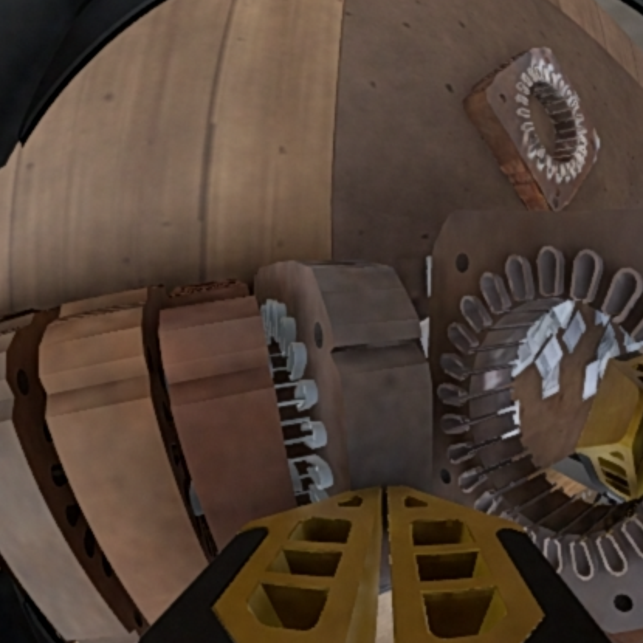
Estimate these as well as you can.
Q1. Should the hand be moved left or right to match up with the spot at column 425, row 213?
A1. Right

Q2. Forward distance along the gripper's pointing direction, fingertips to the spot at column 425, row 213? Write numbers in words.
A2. One hundred seventy millimetres

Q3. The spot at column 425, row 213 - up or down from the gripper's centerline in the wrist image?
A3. Up

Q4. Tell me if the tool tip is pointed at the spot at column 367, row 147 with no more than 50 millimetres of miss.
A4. No

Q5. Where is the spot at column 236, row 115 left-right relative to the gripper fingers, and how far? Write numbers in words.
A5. Left by eighty millimetres

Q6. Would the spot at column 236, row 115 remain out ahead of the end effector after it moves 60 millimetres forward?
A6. Yes

